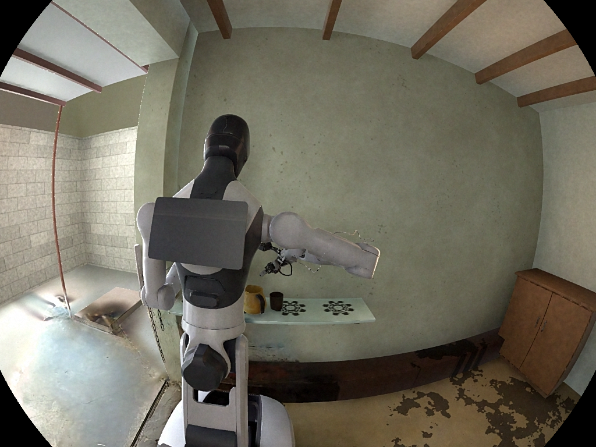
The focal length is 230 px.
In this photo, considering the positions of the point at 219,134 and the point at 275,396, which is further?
the point at 275,396

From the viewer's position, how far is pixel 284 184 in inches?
46.72

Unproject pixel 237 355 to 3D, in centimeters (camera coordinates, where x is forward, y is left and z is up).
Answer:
(66.5, 20.5, -44.4)

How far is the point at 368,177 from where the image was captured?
3.938ft

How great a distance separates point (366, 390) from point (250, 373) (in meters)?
0.792

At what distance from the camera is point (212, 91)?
1084 millimetres

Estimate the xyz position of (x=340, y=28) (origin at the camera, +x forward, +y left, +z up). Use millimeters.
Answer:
(1018, -259, 1180)

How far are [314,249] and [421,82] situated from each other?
1.291 m

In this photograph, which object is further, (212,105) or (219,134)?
(212,105)

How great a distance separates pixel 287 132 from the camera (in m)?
1.145

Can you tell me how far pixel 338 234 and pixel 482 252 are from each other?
117.0 cm

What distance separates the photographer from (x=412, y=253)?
1282 mm

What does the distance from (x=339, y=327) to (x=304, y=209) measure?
30.72 inches

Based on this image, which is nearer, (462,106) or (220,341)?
(220,341)

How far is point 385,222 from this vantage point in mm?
1243

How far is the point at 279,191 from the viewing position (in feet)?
3.908

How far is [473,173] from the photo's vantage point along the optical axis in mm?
1223
